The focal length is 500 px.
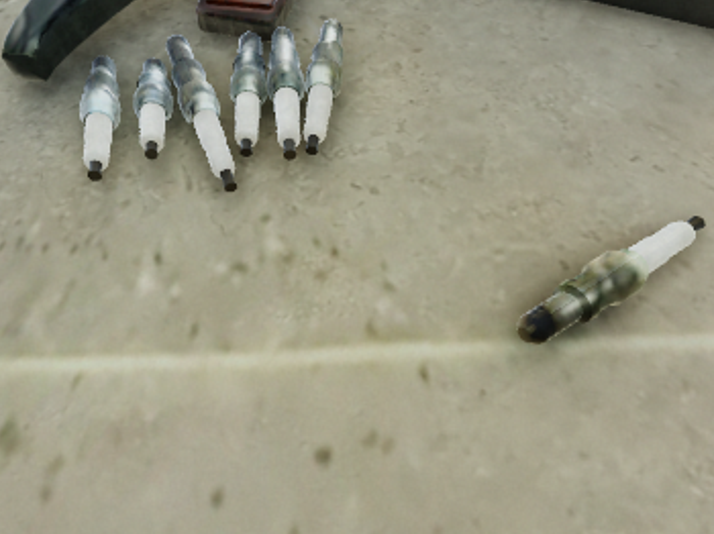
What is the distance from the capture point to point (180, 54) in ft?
0.78

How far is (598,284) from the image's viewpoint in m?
0.18

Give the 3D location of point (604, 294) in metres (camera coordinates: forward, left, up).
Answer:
(0.177, -0.079, -0.010)

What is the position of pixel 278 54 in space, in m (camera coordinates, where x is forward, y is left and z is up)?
(0.243, 0.040, 0.100)

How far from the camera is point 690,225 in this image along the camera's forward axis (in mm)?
201

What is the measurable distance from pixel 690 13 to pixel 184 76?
25.9 cm

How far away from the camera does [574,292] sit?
0.18 metres

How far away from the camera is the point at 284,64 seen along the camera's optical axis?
0.767ft

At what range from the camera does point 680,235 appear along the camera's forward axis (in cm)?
19.5

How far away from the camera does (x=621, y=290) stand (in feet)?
0.59

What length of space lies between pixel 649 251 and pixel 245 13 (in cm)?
21.8

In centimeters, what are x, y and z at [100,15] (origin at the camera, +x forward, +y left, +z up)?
(25.2, 13.4, 12.9)

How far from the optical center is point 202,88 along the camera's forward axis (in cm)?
22.2

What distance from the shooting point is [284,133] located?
0.691ft
